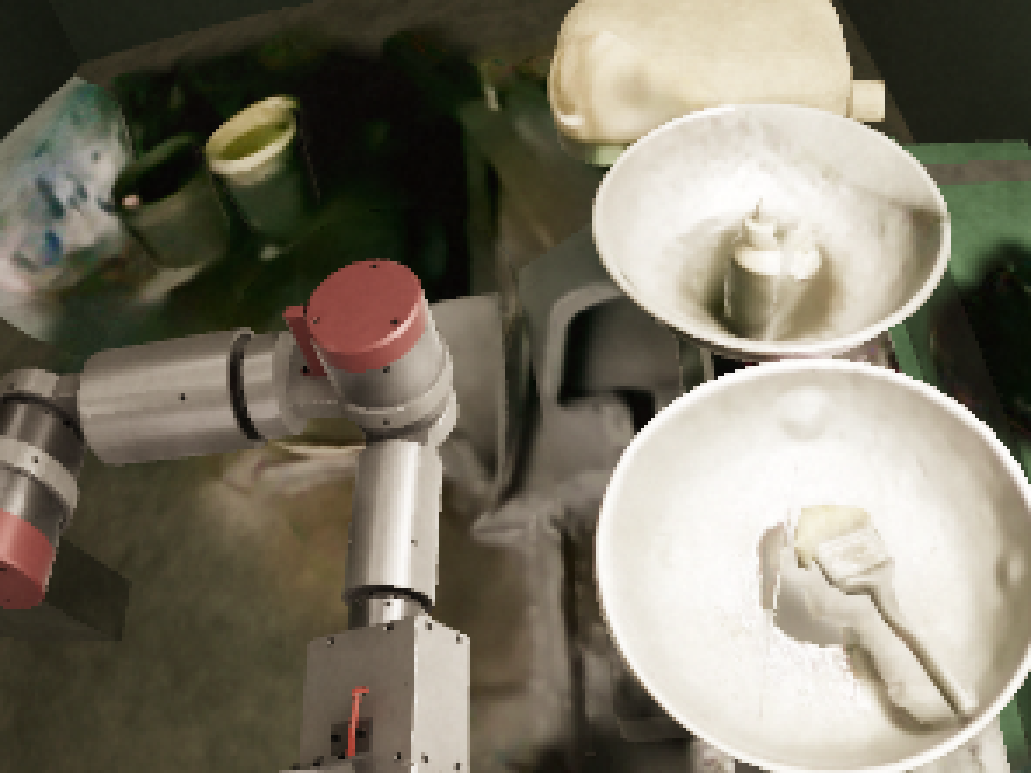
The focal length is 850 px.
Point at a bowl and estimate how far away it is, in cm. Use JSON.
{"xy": [680, 235], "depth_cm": 83.4}
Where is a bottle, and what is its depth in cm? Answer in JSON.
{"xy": [764, 259], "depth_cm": 69.5}
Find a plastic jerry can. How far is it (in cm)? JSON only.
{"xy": [687, 33], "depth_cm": 85.0}
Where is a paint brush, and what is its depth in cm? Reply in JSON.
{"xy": [865, 572], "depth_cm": 59.2}
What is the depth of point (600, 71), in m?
0.82
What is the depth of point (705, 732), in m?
0.48
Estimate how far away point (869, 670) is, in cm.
57.8
